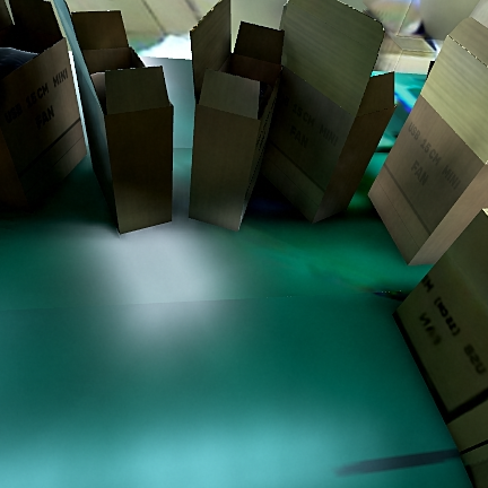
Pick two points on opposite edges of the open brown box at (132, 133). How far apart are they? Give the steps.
Real size ≈ 34.6 cm
Edge pixels: (103, 11), (154, 225)
Apparent size = √((154 − 103)² + (225 − 11)²) = 220 px
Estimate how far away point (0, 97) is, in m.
0.532
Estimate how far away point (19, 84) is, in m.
0.560
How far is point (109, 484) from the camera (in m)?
0.429
